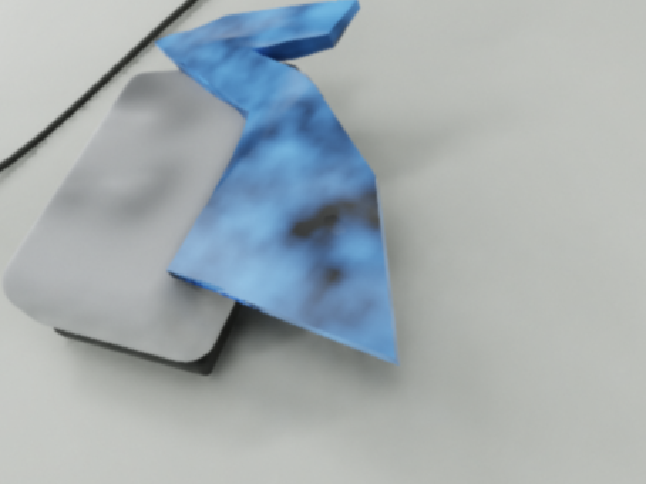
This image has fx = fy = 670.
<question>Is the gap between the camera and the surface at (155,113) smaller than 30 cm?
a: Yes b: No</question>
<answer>a</answer>
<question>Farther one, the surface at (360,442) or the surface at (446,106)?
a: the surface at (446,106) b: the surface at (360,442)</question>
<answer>a</answer>
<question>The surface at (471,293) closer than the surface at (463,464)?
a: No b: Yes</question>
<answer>a</answer>
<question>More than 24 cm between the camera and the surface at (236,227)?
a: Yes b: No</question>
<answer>b</answer>
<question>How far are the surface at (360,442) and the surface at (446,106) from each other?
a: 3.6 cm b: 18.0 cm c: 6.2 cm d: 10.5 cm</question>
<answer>d</answer>
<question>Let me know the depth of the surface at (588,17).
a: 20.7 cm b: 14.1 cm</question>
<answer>a</answer>
